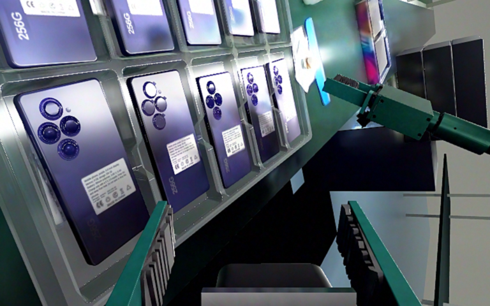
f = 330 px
Would the tool's pointing direction hit within 5 cm of the purple phone at (x=179, y=144)? Reply YES or NO.
Answer: NO
How far forward is the purple phone at (x=179, y=144), measured from the fingertips along where the gripper points? Round it.
Answer: 24 cm
Determine whether the surface at (x=23, y=285) or the surface at (x=235, y=162) is closer to the gripper's fingertip.
Answer: the surface at (x=23, y=285)
